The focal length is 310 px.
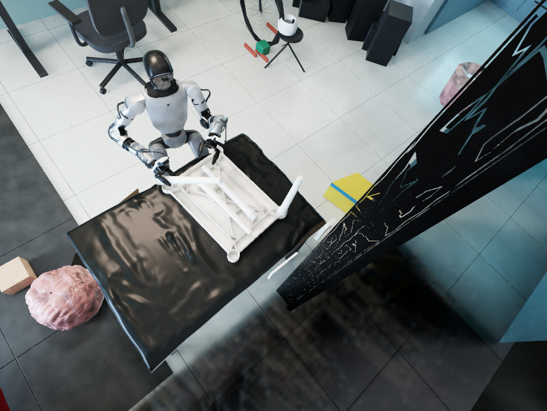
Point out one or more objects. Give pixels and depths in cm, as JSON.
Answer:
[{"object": "white table leg", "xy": [205, 180], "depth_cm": 140.0}, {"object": "black table cover", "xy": [141, 264], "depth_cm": 147.6}]

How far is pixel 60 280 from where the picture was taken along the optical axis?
5.799 ft

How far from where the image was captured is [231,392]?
194.9 centimetres

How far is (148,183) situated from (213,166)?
3.184ft

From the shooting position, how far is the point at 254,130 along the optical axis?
2868 millimetres

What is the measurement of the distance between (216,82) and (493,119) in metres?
2.88

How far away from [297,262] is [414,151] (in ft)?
5.86

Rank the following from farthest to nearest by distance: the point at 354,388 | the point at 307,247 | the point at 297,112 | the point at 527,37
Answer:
1. the point at 297,112
2. the point at 307,247
3. the point at 354,388
4. the point at 527,37

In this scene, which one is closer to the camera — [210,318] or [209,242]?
[210,318]

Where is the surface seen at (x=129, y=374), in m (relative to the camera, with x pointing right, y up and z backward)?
(-0.879, -1.030, -1.892)

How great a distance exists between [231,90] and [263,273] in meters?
2.11

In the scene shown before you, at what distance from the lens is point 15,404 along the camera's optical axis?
174.3 centimetres

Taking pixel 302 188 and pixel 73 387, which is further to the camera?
pixel 302 188

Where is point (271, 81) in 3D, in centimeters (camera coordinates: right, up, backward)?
(-2.5, 127.3, -317.5)

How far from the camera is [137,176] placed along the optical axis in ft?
8.12

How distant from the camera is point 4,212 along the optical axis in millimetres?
2178

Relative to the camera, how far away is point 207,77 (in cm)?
305.1

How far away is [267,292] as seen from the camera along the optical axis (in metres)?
2.25
